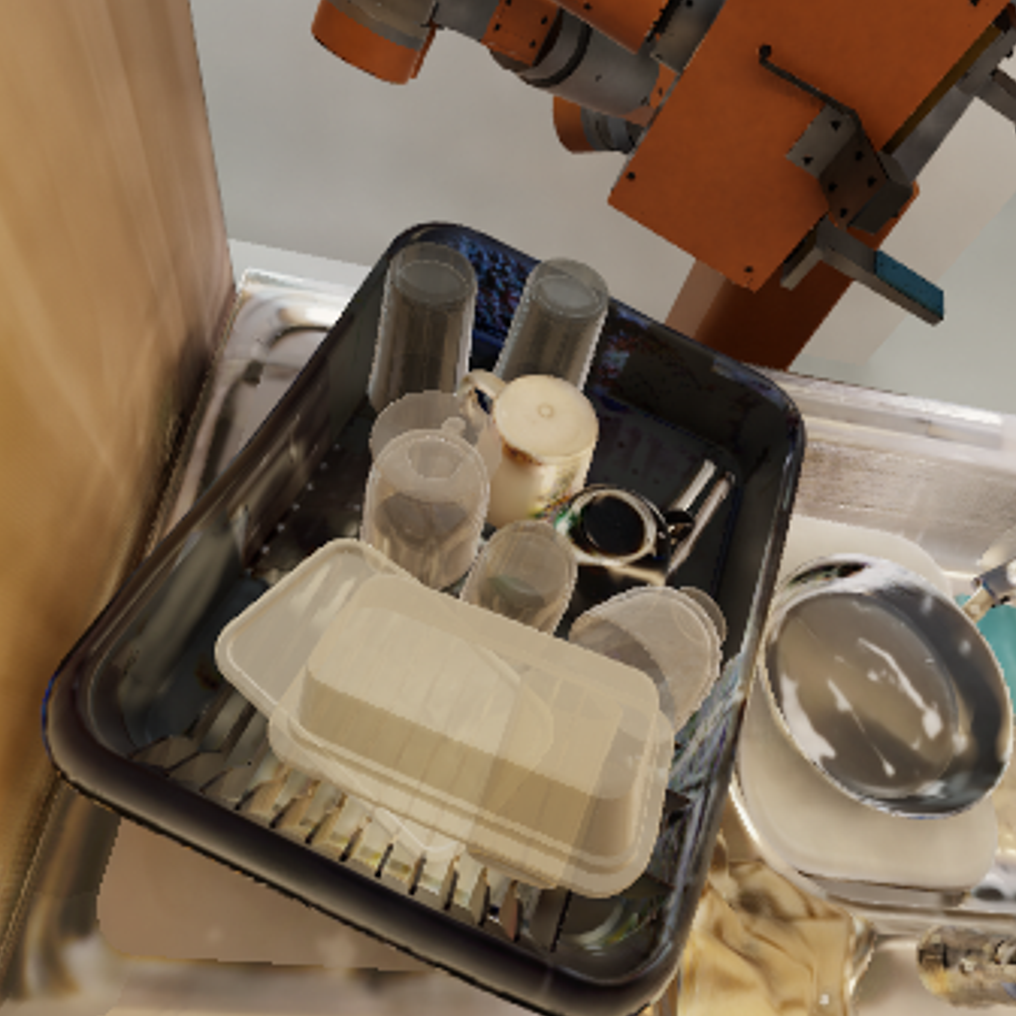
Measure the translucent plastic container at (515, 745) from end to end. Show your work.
Physical span ~ 18.5 cm
Edge pixels: (311, 654), (661, 804)
Apparent span = sqrt((661 - 311)**2 + (804 - 654)**2) = 381 px
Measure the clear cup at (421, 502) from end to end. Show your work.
Physical span ~ 10.6 cm
Edge pixels: (405, 568), (450, 393)
Apparent span = sqrt((450 - 405)**2 + (568 - 393)**2) = 181 px
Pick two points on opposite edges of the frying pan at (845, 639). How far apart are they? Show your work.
Physical span ~ 17.7 cm
Edge pixels: (793, 571), (1000, 666)
Apparent span = sqrt((1000 - 793)**2 + (666 - 571)**2) = 228 px
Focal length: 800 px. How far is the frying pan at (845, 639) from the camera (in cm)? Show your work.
Distance = focal length * physical span / apparent span = 800 * 17.7 / 228 = 62.1 cm
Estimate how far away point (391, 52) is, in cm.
34.5
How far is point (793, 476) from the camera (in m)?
0.510
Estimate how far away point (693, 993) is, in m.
0.400
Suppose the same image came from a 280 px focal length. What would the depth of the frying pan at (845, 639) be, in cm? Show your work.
Distance = focal length * physical span / apparent span = 280 * 17.7 / 228 = 21.7 cm
